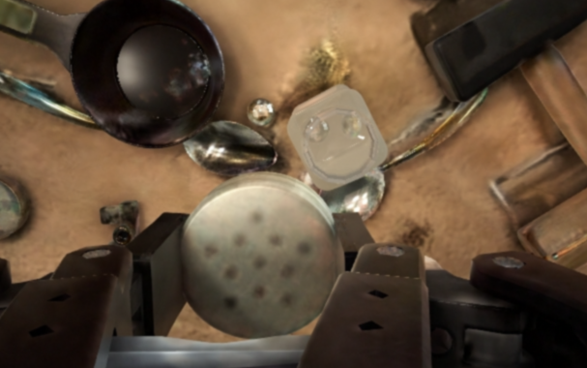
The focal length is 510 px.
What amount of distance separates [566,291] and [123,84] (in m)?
0.311

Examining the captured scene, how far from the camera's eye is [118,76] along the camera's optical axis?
332 mm

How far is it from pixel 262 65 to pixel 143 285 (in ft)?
0.836

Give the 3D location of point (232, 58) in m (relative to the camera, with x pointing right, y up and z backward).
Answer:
(-0.040, 0.082, -0.334)

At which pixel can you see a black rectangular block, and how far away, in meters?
[541, 21], 0.290 meters

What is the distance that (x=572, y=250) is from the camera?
12.08 inches

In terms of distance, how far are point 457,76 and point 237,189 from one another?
0.217 m

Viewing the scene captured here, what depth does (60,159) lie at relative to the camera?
1.146 feet

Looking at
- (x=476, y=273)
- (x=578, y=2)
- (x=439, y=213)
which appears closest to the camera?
(x=476, y=273)

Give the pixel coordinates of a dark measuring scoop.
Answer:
[121, 59]

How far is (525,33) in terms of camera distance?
0.955 ft

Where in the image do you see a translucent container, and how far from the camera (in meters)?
[340, 143], 0.247 meters

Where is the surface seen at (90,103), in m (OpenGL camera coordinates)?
(-0.122, 0.049, -0.308)

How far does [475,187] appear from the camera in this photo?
0.348 meters

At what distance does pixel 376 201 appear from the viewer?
34.1cm

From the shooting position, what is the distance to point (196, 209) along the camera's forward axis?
12.2cm

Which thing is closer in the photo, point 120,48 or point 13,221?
point 120,48

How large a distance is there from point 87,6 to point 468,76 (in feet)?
0.796

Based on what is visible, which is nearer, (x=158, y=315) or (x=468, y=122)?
(x=158, y=315)

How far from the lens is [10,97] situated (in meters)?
0.341
